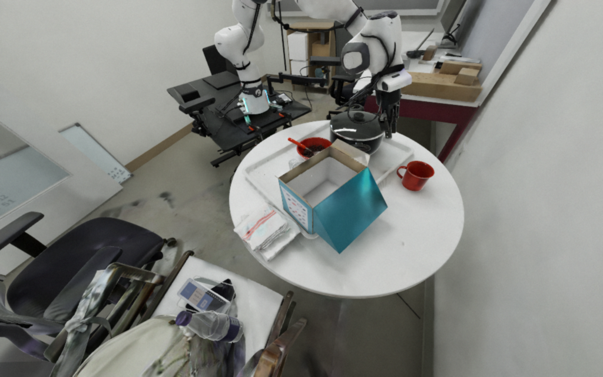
Check whether the white towel seen at x=284, y=230 measures more than 0.1 metres from side to side.
Yes
How far into the scene is the white towel seen at x=284, y=230, counting from the camera?
0.585 metres
